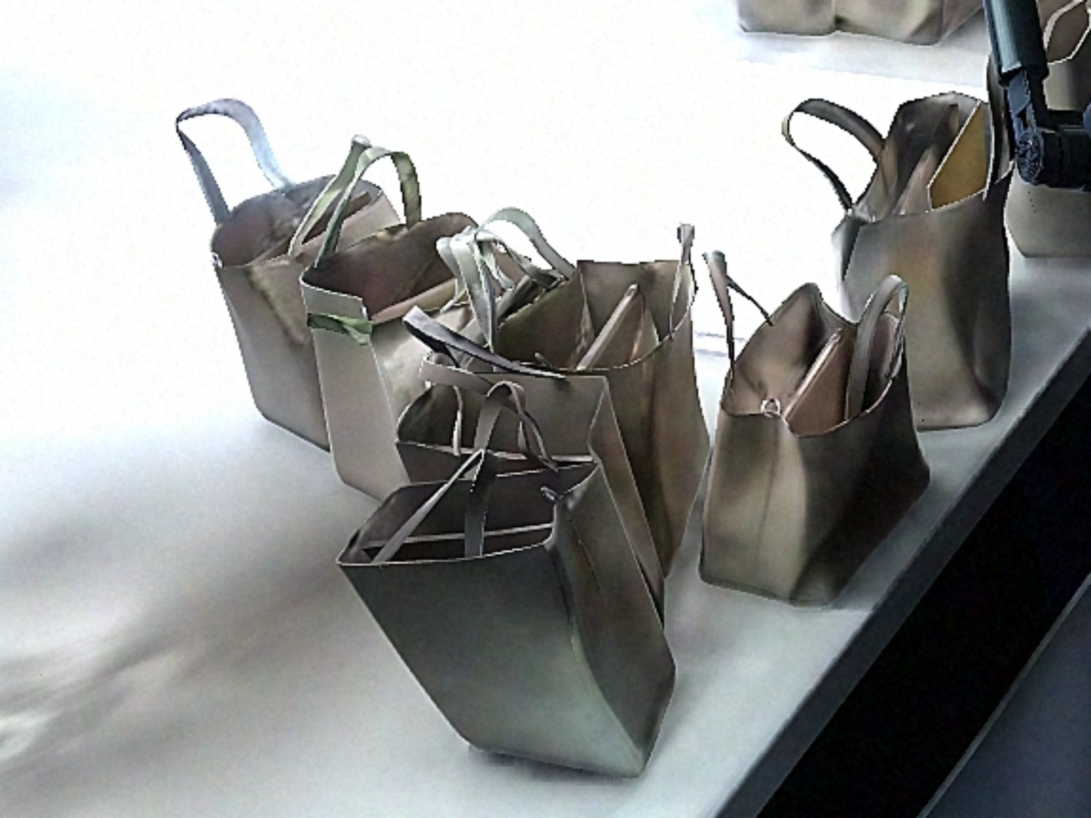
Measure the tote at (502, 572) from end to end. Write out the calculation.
Real size ≈ 35.2 cm
Endpoints: (411, 484), (660, 726)
Apparent size = √((660 - 411)² + (726 - 484)²) = 347 px
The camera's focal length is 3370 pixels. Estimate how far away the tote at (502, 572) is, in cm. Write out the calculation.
Depth = focal length · real size / apparent size = 3370 · 35.2 / 347 = 341.9 cm
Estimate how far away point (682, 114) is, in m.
4.47
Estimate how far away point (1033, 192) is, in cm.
395.7
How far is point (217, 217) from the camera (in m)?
3.95
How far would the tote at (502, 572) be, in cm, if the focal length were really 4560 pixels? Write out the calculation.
Depth = focal length · real size / apparent size = 4560 · 35.2 / 347 = 462.6 cm
